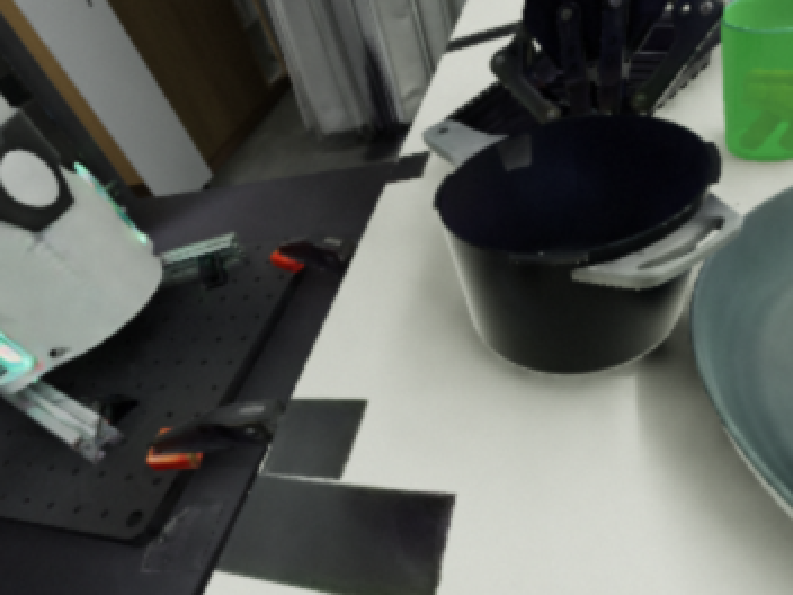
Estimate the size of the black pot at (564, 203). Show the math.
True size: about 13.3 cm
Edges: (579, 115), (591, 374)
Size in the image = sqrt((591 - 579)^2 + (374 - 115)^2) = 259 px
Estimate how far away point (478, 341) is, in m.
0.28
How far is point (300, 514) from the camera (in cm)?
23.5
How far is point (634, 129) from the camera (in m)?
0.24
